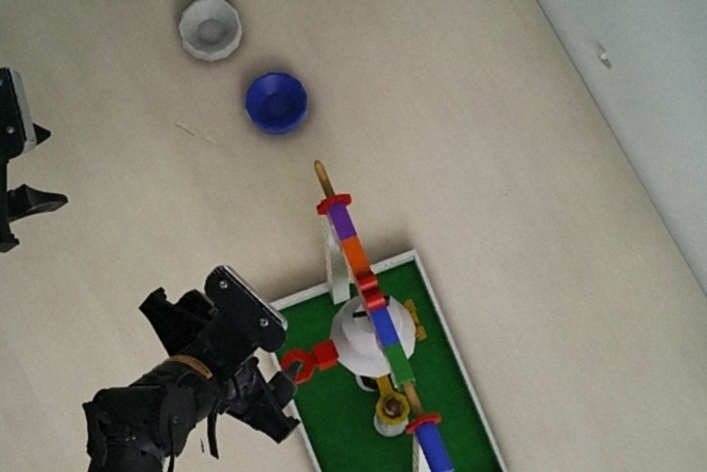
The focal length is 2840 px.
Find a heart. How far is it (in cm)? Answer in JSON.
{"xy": [368, 288], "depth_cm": 235.5}
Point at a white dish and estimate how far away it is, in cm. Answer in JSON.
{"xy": [215, 23], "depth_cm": 274.0}
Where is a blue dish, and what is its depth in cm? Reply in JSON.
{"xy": [279, 107], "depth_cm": 271.2}
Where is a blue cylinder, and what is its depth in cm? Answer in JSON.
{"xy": [439, 456], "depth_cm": 231.3}
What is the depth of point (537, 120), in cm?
270.5
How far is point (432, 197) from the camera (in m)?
2.686
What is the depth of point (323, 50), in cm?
273.4
